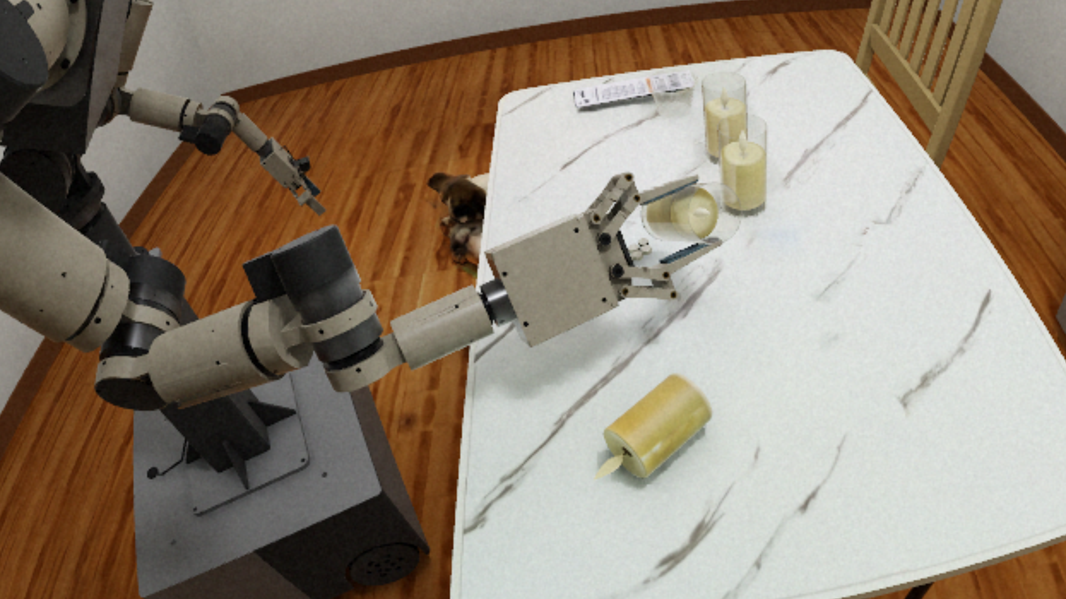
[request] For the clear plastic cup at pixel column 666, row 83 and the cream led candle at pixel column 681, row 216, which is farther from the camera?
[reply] clear plastic cup
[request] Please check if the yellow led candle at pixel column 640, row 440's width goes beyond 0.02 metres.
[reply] yes
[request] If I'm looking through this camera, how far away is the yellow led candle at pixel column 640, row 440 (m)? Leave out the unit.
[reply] 0.486
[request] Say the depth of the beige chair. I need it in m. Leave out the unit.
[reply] 1.122
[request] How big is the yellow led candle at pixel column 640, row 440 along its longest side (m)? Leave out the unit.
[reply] 0.104
